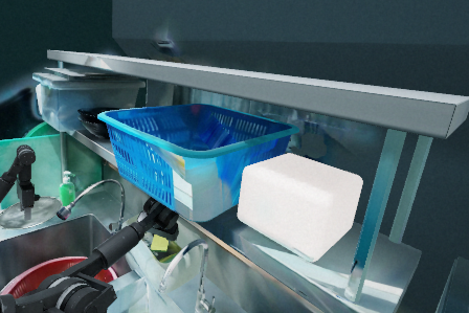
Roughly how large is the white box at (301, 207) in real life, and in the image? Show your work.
Actual span ≈ 23.9 cm
Opposite edges: (240, 187), (352, 224)
Span in the image = sqrt((352 - 240)^2 + (224 - 187)^2) = 118 px
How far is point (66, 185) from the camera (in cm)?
136.8
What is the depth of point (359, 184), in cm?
55.4
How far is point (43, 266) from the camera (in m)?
1.254
